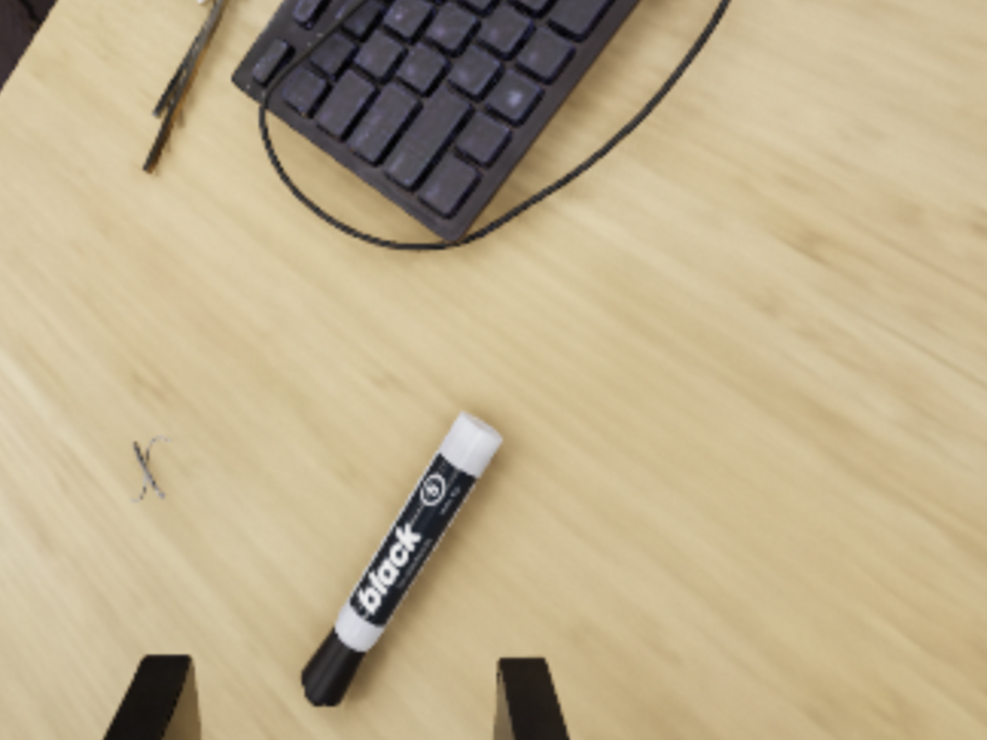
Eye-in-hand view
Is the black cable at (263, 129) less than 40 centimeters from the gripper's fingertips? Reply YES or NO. YES
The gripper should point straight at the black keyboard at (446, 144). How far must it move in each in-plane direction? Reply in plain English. To face the black keyboard at (446, 144) head-on, the hand should translate 2.6 centimeters right and 8.2 centimeters up.
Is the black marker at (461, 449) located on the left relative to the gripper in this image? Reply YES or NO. NO
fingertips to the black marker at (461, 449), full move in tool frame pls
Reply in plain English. The fingertips will meet the black marker at (461, 449) after a gripper-frame move of 3.0 centimeters right, 2.3 centimeters down and 13.1 centimeters forward.
